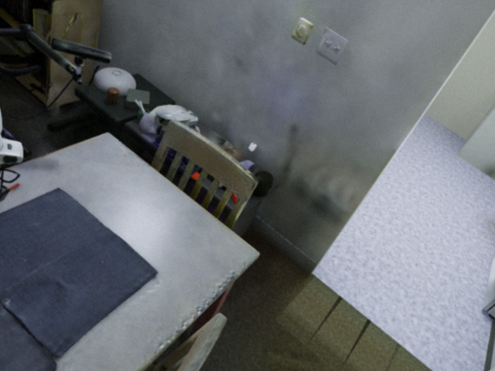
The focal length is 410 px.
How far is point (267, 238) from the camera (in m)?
2.521
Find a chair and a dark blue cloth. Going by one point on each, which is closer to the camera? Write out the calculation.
Chair: pixel (185, 145), depth ≈ 156.5 cm
Dark blue cloth: pixel (44, 264), depth ≈ 109.4 cm
Depths: 109.4 < 156.5
Closer to the camera: dark blue cloth
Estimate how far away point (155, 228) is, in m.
1.327
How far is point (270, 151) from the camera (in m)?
2.281
